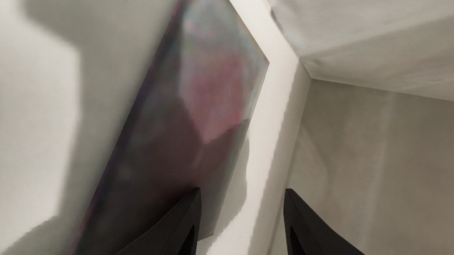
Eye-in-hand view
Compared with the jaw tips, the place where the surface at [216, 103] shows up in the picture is higher.
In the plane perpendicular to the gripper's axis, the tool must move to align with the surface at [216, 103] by 1.2 cm left and 4.1 cm up.
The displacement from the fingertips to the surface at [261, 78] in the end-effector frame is 1.1 cm right, 4.1 cm up and 5.7 cm forward.
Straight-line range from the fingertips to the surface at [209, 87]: 5.3 cm.
